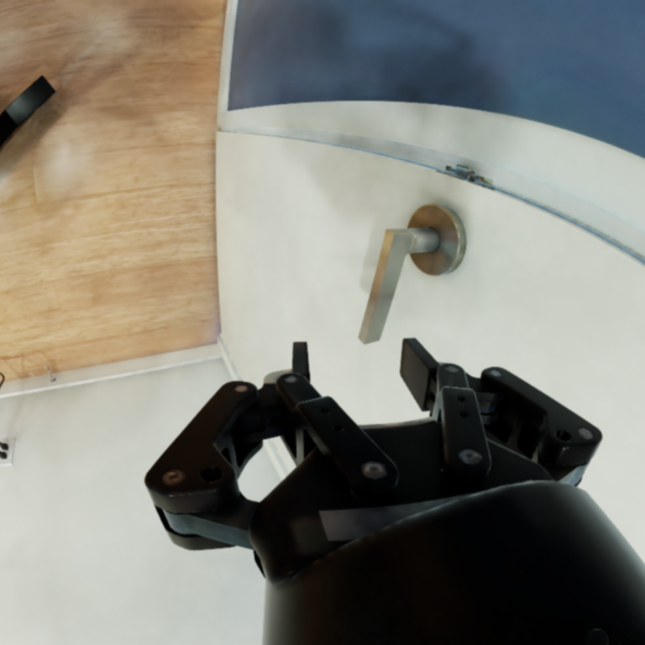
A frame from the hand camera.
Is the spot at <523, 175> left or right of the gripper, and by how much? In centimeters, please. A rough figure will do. right: 14 cm
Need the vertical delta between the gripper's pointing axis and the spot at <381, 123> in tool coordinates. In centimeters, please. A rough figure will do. up: 18 cm
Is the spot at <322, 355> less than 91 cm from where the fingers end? yes
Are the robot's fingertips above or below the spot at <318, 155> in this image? below
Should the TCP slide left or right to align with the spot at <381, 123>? right
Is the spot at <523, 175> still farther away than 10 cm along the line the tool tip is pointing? no
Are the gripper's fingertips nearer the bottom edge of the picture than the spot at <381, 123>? yes
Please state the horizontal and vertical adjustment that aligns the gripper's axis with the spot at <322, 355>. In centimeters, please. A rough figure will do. right: 2 cm; down: 16 cm
